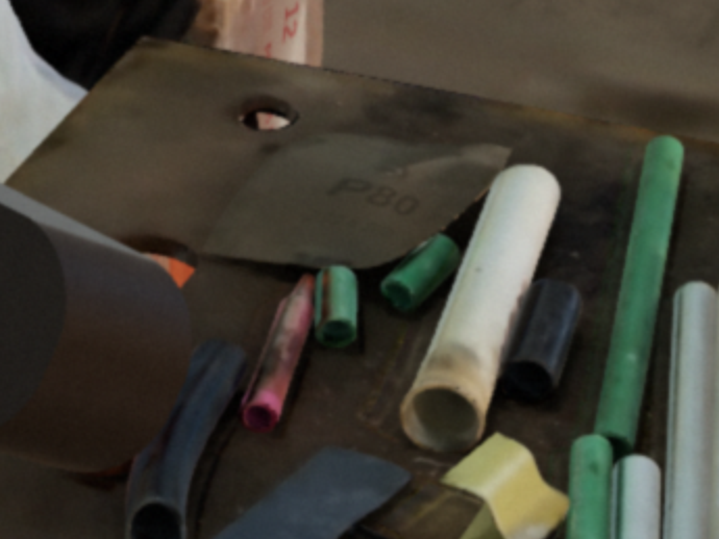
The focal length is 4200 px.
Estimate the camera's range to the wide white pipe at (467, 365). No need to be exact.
1.9m
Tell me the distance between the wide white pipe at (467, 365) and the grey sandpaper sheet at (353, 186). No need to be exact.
0.2m
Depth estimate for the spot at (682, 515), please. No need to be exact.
1.8m
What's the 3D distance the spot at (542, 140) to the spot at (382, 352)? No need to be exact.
0.2m
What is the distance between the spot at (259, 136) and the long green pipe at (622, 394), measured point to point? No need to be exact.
0.3m
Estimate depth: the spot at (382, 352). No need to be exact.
1.9m
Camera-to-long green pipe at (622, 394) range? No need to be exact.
1.9m
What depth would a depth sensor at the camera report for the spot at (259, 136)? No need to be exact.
2.1m
